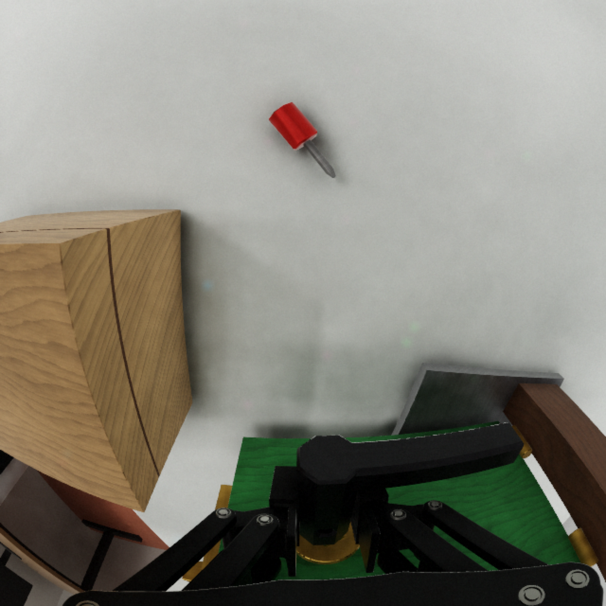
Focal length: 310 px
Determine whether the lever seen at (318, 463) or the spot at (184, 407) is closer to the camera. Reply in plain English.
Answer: Closer: the lever seen at (318, 463)
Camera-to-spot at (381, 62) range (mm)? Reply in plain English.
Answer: The camera is 93mm from the spot at (381, 62).
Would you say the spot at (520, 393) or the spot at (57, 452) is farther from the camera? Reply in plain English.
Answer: The more distant is the spot at (520, 393).
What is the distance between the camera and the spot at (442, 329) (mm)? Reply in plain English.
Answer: Its depth is about 136mm.
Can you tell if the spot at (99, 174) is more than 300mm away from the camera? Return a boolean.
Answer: False
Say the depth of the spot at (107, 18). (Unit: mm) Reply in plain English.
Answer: Close to 79mm.
